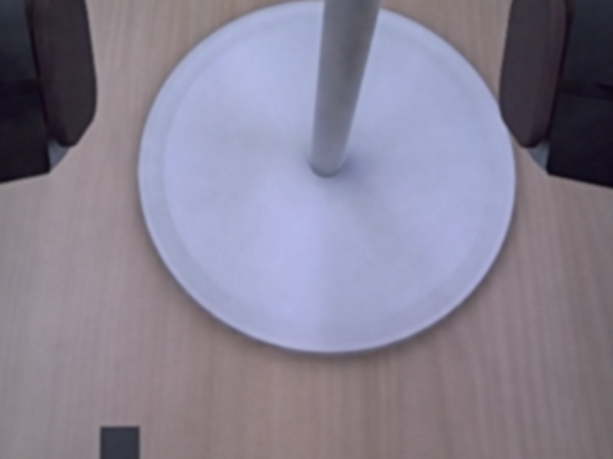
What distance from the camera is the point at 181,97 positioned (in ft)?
1.211

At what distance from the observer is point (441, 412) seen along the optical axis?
1.111 feet

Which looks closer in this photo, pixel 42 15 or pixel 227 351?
pixel 42 15

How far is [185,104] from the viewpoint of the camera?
36.8 cm

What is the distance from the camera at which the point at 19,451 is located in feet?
1.065

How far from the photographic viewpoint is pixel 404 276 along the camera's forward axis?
0.346 metres

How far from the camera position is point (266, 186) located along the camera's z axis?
35.5 cm

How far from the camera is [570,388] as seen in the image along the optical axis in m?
0.344

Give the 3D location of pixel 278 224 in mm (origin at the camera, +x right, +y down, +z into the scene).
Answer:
(-15, -3, 350)

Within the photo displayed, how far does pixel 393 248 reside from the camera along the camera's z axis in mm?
349

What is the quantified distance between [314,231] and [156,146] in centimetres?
10.0

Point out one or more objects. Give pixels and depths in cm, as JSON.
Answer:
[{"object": "white utensil stand", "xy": [297, 186], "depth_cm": 35.5}]

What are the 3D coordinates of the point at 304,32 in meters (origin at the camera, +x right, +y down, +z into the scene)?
(-0.002, -0.117, 0.383)

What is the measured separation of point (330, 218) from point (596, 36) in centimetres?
24.9

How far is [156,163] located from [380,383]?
169mm

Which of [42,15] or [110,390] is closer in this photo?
[42,15]

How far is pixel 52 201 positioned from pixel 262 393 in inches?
6.22
